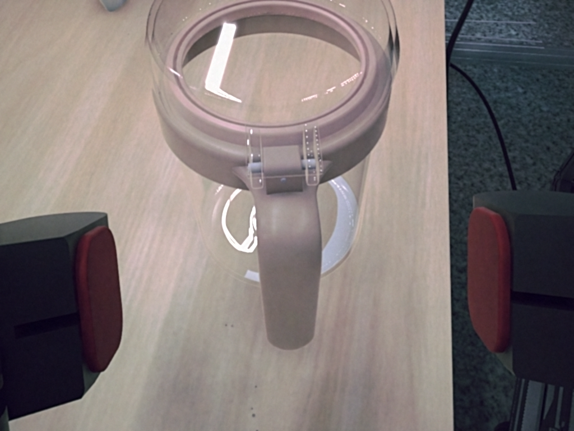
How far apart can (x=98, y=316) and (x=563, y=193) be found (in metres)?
0.127

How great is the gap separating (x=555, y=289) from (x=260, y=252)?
0.232ft

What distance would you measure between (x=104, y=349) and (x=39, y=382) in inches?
0.68

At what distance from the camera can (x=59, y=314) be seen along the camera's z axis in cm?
11.1

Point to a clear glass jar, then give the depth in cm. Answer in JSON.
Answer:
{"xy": [300, 140], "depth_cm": 12.9}

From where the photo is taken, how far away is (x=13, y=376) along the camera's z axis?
0.107 meters

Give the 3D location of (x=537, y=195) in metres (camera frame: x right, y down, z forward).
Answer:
(0.069, -0.005, 0.139)

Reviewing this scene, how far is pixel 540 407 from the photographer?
0.640m

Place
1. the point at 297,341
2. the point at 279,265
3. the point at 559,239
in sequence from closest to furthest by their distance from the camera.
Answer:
the point at 559,239 < the point at 279,265 < the point at 297,341

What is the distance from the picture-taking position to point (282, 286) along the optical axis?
14.5cm

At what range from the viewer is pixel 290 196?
137 mm

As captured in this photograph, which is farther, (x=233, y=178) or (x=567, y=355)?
(x=233, y=178)

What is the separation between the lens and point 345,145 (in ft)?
0.485

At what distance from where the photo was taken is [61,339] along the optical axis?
0.367 feet

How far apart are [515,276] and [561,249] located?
0.011 metres

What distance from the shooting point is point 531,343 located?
112 millimetres

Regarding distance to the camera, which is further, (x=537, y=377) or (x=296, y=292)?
(x=296, y=292)

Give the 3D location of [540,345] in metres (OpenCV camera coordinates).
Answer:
(0.056, 0.029, 0.111)
